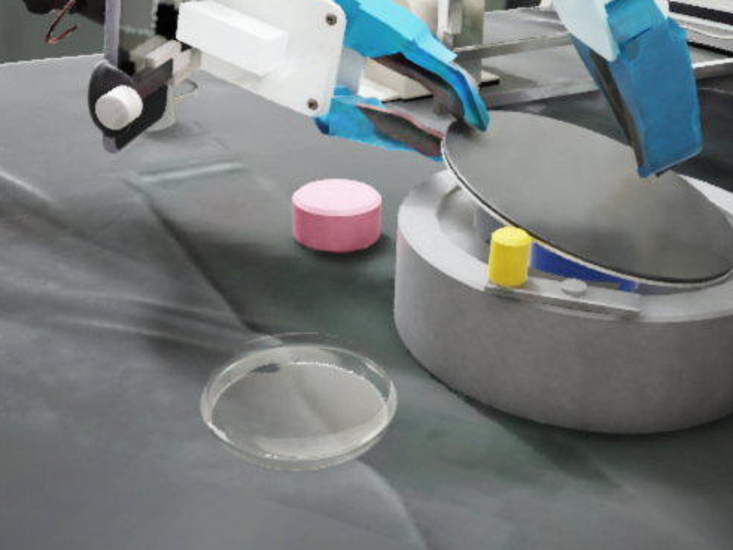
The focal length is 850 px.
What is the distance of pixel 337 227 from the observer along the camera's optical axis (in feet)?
1.870

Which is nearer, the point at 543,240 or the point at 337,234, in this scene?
the point at 543,240

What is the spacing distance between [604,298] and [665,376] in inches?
1.96

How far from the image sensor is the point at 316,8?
0.484 metres

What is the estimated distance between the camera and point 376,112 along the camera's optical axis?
1.640 feet

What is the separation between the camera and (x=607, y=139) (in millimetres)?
532

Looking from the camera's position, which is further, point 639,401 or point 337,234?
point 337,234

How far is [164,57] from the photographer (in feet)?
1.623

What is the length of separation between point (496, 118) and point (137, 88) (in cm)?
20.7

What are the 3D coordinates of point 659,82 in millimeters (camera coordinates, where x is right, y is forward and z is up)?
(124, 362, 82)

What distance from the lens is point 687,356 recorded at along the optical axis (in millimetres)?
395

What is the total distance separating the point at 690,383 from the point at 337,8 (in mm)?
275

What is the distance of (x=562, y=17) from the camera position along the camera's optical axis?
1.340ft

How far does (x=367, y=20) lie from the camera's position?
473 millimetres

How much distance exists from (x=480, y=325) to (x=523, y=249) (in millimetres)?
49

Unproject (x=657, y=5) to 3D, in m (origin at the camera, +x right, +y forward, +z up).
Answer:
(0.120, 0.350, 0.111)

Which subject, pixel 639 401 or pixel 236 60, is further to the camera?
pixel 236 60
